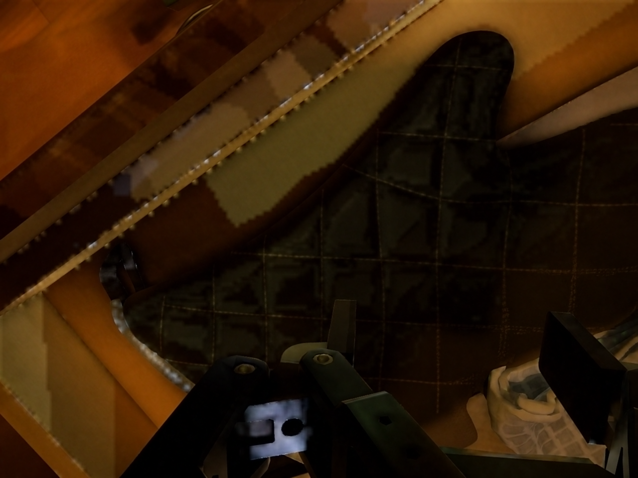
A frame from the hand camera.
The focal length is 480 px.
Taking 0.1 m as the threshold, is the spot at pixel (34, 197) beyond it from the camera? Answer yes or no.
yes
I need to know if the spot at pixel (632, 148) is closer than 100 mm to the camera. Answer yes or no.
no
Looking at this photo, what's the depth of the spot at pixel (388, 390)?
27.0 cm or so.
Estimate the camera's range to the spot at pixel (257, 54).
Its depth is about 18.7 cm.
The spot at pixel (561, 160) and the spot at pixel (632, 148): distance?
It comes to 3.1 cm.
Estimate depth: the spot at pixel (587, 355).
The depth is 12.6 cm.
